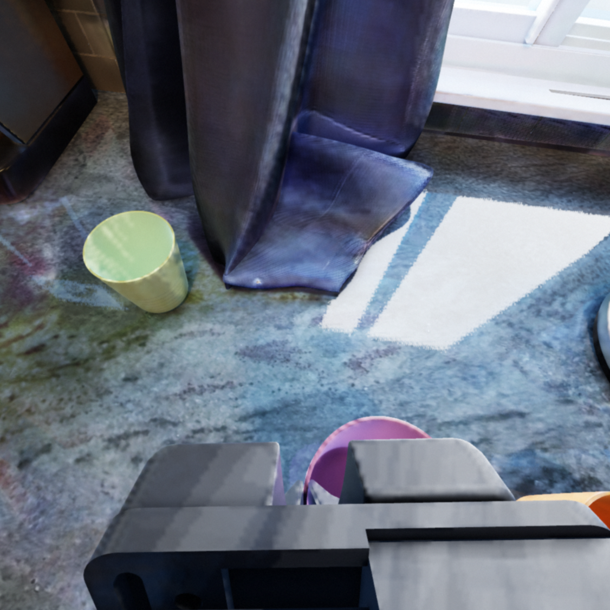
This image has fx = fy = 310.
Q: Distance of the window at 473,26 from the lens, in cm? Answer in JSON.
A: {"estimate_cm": 39.8}
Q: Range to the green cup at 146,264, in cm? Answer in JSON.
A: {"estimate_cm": 33.1}
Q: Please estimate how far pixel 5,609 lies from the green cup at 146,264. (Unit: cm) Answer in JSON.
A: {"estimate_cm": 29.5}
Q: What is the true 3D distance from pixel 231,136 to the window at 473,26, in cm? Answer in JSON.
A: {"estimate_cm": 36.8}
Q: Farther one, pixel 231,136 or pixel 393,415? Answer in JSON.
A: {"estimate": "pixel 393,415"}
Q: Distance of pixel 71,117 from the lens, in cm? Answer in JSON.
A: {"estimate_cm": 43.1}
